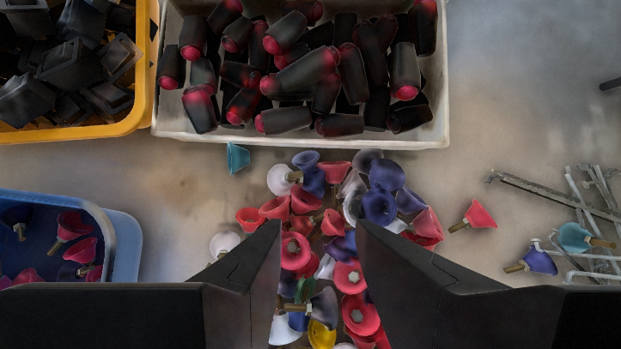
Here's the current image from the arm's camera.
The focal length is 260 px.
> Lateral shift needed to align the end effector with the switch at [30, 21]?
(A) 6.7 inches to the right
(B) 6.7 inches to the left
(B) 6.7 inches to the left
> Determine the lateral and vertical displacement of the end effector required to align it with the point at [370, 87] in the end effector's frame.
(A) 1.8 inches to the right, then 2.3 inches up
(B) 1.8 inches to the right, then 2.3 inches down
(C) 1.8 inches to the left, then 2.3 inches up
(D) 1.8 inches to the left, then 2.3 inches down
(A) 1.8 inches to the right, then 2.3 inches up
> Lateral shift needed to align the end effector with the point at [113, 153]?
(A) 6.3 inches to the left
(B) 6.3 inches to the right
(A) 6.3 inches to the left
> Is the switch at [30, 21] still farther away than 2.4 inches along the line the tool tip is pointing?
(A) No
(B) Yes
(B) Yes
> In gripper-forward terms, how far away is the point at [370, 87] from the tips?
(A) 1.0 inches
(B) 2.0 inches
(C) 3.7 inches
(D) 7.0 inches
(C) 3.7 inches
